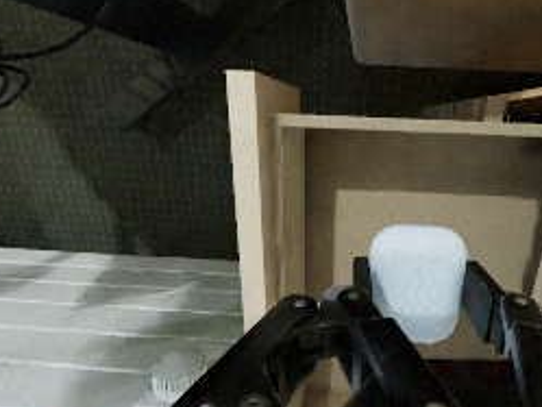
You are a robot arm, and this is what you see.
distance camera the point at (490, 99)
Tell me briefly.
The point at (490, 99) appears at a camera distance of 11.5 inches.

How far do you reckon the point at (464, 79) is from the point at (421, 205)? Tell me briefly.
As the crow flies, the point at (464, 79) to the point at (421, 205) is 23.8 inches.

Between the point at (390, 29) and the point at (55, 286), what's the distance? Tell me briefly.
The Euclidean distance from the point at (390, 29) to the point at (55, 286) measures 30.2 inches.

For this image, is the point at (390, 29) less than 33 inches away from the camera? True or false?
true

